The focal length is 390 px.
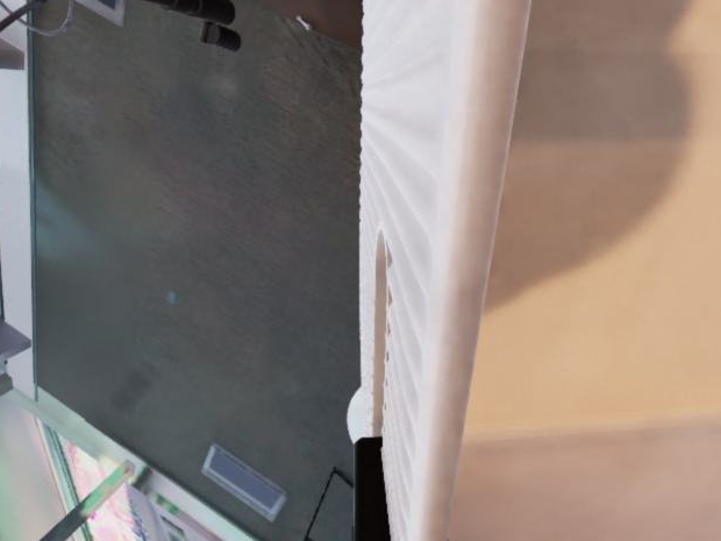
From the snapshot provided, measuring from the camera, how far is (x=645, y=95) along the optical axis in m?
0.178

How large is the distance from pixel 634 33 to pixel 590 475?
24.1 centimetres

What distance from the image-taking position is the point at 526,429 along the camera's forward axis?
26.0 centimetres

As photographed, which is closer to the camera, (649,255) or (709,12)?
(709,12)

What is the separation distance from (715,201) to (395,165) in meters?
0.236

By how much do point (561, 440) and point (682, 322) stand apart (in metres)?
0.107

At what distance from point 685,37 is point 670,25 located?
10 millimetres

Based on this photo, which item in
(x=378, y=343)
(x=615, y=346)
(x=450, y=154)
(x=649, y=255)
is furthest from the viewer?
(x=615, y=346)

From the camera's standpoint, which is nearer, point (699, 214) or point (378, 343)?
point (378, 343)

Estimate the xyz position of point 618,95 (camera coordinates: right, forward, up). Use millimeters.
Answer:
(120, 177, 81)

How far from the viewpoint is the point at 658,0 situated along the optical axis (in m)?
0.161

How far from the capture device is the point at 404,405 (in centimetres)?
5.6

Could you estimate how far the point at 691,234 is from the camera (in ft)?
0.697

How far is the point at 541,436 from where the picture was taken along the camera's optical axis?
0.851ft

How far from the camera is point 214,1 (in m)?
0.314

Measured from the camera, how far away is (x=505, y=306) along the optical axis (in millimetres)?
220

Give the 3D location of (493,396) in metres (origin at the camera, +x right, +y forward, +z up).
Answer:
(0.086, 0.247, -0.081)

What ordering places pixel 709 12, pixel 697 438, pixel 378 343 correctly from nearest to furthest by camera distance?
pixel 378 343, pixel 709 12, pixel 697 438

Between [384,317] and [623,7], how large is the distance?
17.1cm

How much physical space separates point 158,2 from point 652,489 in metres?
0.452

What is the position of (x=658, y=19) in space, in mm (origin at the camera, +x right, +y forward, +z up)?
(129, 164, 108)

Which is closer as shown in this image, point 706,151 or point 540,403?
point 706,151

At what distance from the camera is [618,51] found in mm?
169
